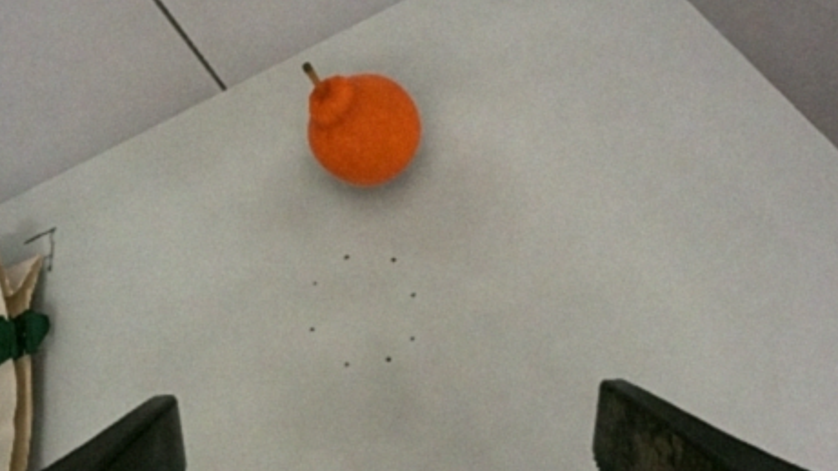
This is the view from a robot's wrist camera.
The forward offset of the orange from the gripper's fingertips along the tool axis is 0.221 m.
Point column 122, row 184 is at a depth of 0.462 m.
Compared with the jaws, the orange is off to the left.
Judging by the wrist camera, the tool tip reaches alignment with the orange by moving up.
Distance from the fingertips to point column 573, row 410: 0.198 m.
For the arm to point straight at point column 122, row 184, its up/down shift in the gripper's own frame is 0.005 m up.
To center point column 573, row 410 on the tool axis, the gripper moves 0.114 m to the right and 0.090 m down.
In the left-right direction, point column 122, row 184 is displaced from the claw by 0.237 m to the left.
